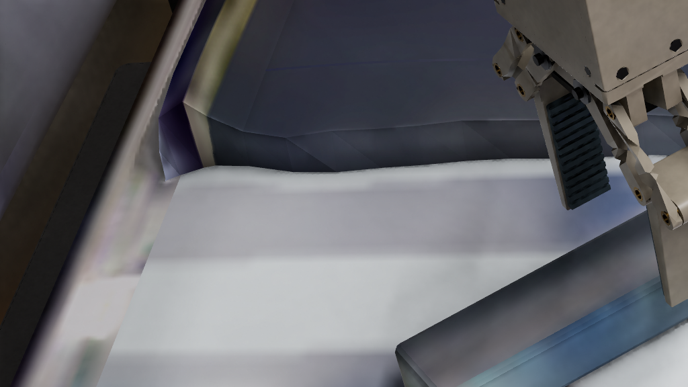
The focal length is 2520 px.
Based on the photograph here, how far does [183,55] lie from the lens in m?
1.18

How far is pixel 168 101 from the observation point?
1.15 meters

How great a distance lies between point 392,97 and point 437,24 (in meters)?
0.06

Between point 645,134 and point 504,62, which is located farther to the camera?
point 645,134

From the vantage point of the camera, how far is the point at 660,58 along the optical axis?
90.6cm

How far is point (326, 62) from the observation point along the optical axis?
1.17 metres

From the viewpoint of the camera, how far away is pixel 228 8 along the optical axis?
1194 millimetres

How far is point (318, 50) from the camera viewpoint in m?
1.18

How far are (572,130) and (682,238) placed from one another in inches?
3.02

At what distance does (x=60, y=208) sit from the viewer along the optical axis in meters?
2.03

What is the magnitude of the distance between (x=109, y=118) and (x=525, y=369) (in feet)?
3.82

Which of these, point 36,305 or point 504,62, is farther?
point 36,305

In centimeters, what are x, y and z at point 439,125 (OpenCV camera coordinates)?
(4.2, -3.0, 111.6)

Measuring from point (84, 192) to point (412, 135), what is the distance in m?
0.95

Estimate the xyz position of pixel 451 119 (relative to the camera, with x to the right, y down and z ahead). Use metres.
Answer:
(0.047, -0.033, 1.116)

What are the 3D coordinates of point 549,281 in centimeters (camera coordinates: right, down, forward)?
(8.2, 3.5, 100.6)

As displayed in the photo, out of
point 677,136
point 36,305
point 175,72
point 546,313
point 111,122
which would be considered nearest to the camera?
point 546,313

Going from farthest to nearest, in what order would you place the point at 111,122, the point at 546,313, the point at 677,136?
1. the point at 111,122
2. the point at 677,136
3. the point at 546,313

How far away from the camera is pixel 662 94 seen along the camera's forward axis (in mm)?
919

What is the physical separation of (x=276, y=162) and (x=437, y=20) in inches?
4.11

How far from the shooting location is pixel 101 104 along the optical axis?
2.12 meters

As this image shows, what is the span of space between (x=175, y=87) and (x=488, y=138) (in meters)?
0.15

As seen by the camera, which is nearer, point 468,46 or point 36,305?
point 468,46
